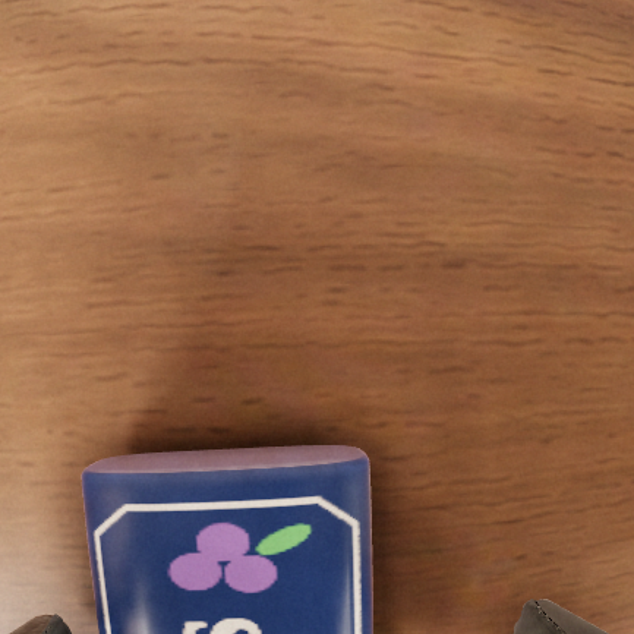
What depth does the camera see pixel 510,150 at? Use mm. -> Its depth is about 106 millimeters.
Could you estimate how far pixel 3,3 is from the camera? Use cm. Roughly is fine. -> Somewhere near 10 centimeters.
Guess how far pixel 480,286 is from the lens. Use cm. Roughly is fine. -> Pixel 480,286 sits about 10 centimeters away.
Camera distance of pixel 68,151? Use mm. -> About 102 millimeters from the camera.
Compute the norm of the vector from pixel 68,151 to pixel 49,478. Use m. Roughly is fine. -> Best guess: 0.06 meters.
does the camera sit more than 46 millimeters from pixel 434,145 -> Yes
